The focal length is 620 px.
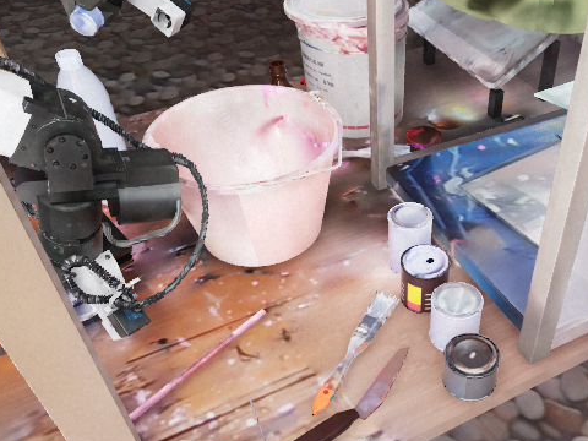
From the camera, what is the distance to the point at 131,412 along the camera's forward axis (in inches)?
27.05

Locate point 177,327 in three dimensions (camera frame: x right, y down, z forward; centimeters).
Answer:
(-13.5, 13.0, 77.4)

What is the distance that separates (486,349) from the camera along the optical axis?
635 millimetres

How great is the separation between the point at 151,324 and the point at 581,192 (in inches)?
20.44

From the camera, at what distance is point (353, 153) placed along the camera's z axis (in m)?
1.02

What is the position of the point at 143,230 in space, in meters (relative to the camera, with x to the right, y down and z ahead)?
(-0.203, 0.018, 0.927)

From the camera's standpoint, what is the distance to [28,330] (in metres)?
0.48

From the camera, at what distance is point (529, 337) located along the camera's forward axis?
64.3cm

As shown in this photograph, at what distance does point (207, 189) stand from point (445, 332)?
0.31 metres

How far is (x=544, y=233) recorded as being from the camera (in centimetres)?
56.5

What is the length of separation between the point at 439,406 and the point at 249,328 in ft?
0.80

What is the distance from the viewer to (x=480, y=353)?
2.075 feet

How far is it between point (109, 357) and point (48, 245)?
0.509 ft

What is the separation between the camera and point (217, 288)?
819 mm

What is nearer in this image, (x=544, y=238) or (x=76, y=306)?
(x=544, y=238)

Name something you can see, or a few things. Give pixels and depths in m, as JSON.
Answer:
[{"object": "paintbrush", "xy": [360, 335], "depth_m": 0.716}, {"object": "knife", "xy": [370, 397], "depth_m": 0.654}, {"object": "long thin rod", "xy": [174, 384], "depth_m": 0.699}]

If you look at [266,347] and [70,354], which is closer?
[70,354]

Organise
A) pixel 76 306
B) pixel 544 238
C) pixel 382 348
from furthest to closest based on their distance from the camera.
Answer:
pixel 76 306, pixel 382 348, pixel 544 238
